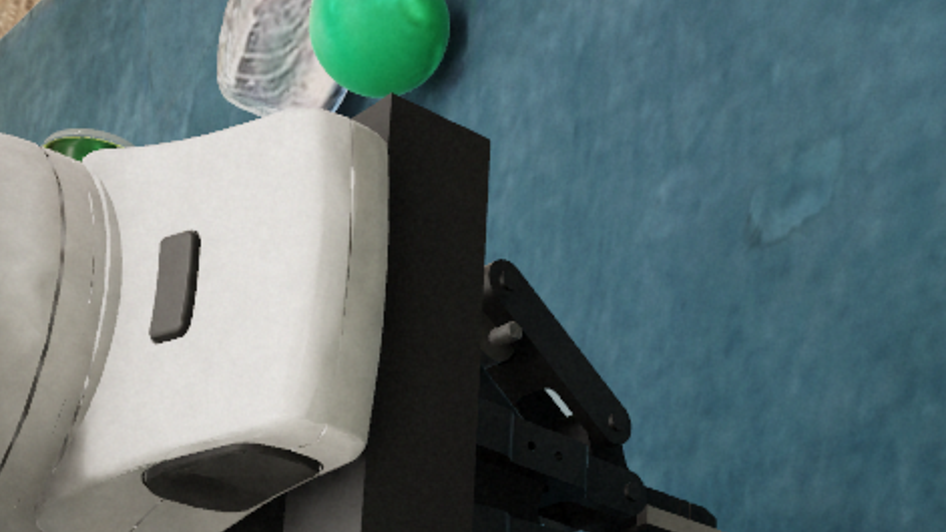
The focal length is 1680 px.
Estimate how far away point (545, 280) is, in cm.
66.6
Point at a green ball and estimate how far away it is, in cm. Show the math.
Position in the image: (380, 33)
Endpoints: (309, 25), (449, 25)
Size in pixels = 449 - 309 = 140 px
Actual size: about 6.2 cm
Depth = focal length * actual size / size in pixels = 1680 * 6.2 / 140 = 74.4 cm
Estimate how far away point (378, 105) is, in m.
0.325
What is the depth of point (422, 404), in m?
0.309
